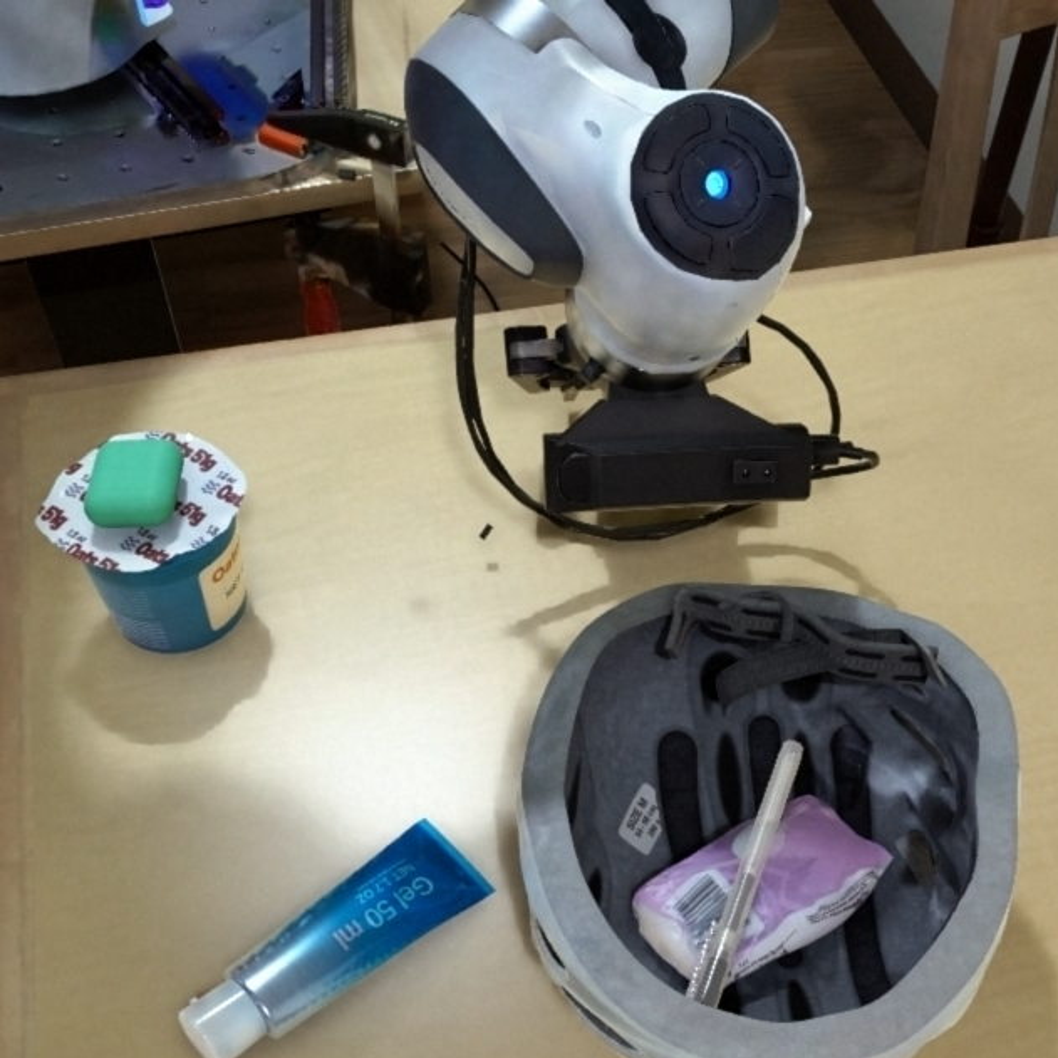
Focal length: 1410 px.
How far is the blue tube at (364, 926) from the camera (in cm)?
67.5
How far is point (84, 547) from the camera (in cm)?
69.5
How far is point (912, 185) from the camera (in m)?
2.383
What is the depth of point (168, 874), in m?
0.680
